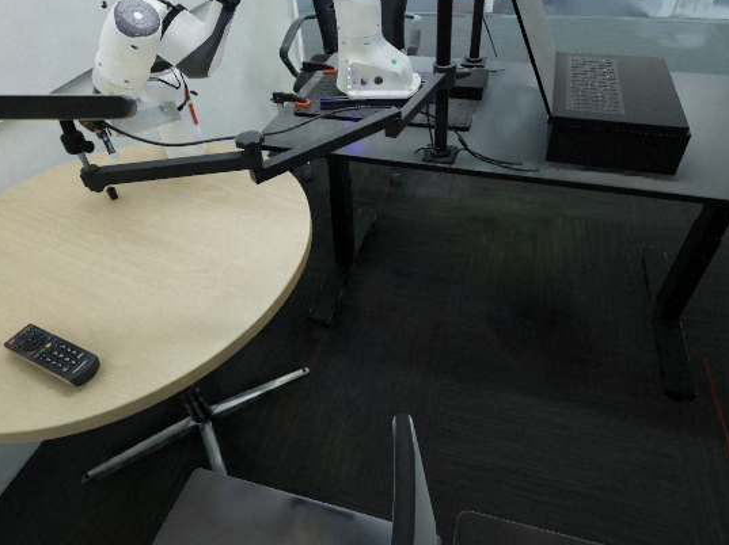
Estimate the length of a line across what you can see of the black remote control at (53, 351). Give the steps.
True size ≈ 5.3 cm
Edge pixels: (44, 370), (61, 337)
Size in the image = √((61 − 44)² + (370 − 337)²) = 37 px
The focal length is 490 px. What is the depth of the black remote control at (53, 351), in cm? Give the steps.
Distance from the camera = focal length × true size ÷ size in the image = 490 × 5.3 ÷ 37 = 70.2 cm
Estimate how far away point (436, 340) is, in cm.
155.1
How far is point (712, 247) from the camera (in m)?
1.274
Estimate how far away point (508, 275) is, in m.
1.747
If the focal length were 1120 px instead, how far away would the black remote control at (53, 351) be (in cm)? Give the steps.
Distance from the camera = focal length × true size ÷ size in the image = 1120 × 5.3 ÷ 37 = 160.4 cm
